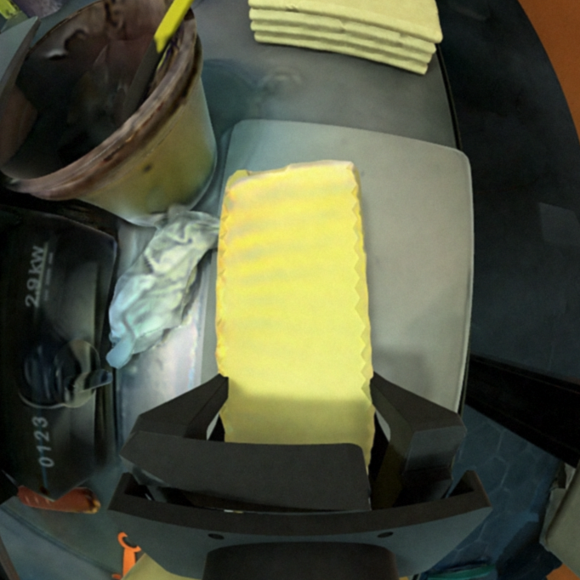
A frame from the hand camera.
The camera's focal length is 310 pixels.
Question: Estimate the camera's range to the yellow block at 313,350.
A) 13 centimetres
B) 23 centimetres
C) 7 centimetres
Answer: A

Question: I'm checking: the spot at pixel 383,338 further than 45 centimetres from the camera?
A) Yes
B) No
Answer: B

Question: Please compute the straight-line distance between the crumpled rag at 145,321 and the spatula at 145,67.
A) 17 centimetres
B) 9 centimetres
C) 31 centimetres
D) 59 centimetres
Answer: A

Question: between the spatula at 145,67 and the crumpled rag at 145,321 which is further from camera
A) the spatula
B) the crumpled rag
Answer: B

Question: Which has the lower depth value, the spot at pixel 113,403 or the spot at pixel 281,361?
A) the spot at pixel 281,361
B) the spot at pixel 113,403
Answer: A

